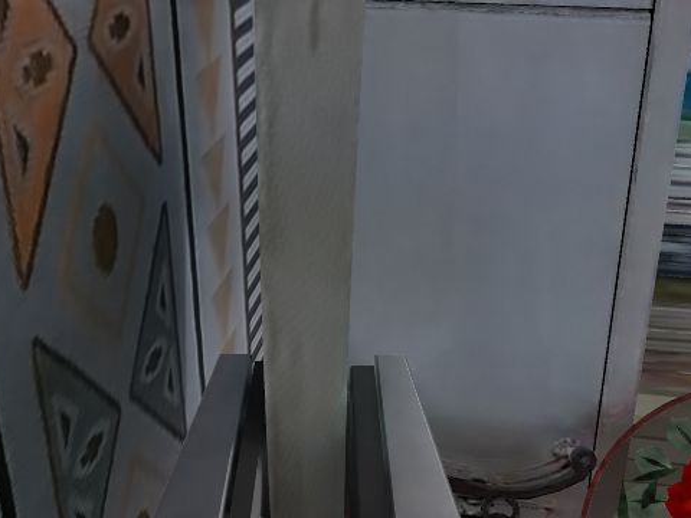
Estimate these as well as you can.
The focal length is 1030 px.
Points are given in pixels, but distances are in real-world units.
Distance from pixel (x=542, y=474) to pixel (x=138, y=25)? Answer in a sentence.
The segment joining pixel (x=138, y=25) and pixel (x=542, y=474) has a length of 53.3 centimeters.
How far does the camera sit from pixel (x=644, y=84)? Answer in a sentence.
From where the picture was taken, pixel (x=644, y=84) is about 61.0 centimeters away.
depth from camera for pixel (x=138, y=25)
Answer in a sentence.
From where the picture was taken, pixel (x=138, y=25) is about 27.8 centimeters away.
